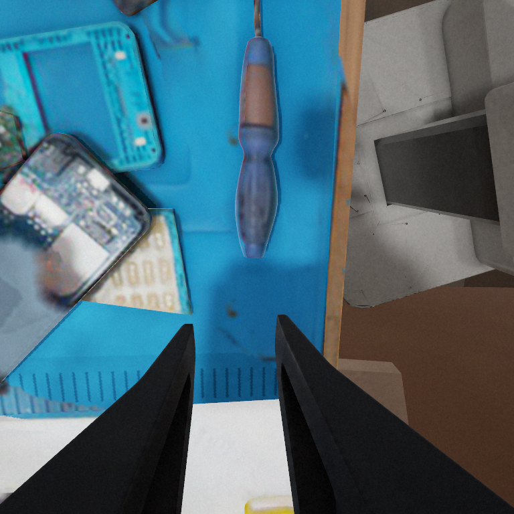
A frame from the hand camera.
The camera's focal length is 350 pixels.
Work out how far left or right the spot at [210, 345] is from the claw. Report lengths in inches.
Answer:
0.5 inches left, more or less.
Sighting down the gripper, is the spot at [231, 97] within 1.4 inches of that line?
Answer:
no
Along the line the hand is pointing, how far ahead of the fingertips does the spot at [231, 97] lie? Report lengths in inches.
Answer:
Around 2.8 inches forward.
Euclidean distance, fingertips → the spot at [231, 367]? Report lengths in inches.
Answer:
About 2.5 inches from the spot at [231, 367].
